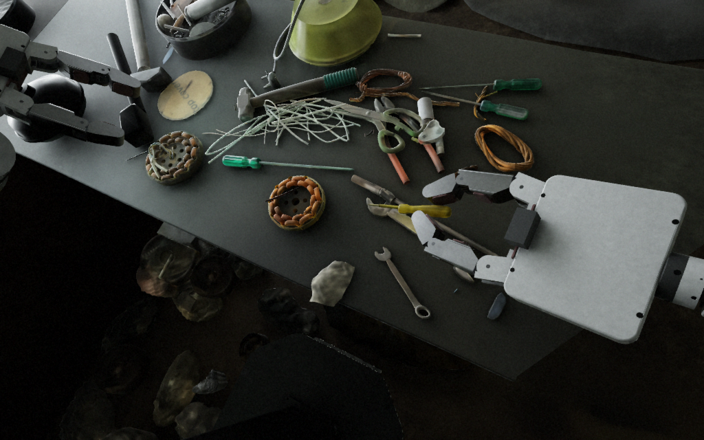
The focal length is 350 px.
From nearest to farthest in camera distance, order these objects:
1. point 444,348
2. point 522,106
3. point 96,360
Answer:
point 444,348 → point 522,106 → point 96,360

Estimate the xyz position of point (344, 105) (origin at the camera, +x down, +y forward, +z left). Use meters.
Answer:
(-0.239, 0.730, 0.016)

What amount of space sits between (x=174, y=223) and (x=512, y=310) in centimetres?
66.1

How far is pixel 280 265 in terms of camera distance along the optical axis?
2.116ft

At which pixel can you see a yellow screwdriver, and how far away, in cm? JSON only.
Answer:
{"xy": [445, 213], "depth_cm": 51.6}

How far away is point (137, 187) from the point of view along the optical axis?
78.8 cm

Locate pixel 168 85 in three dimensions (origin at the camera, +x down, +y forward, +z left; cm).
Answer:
(-34.1, 88.7, 46.6)

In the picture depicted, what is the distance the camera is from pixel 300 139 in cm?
73.2

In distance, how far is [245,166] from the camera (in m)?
0.732

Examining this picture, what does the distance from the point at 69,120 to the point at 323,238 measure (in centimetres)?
46.8

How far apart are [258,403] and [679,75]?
1.256 m

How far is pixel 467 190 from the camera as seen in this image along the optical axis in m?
0.500

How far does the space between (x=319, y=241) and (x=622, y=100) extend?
0.600 metres

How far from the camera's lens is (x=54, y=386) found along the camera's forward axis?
1.375 m

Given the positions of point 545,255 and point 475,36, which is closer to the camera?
point 545,255

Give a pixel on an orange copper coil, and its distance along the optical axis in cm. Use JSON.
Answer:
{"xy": [514, 167], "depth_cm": 59.2}

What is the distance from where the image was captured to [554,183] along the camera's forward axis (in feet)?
1.346

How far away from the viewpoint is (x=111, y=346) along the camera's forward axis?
4.711 feet

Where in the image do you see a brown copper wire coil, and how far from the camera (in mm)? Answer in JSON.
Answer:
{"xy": [377, 91], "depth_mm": 730}

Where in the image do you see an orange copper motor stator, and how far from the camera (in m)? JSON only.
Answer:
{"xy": [304, 183], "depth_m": 0.666}

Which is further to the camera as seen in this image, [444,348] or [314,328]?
[314,328]
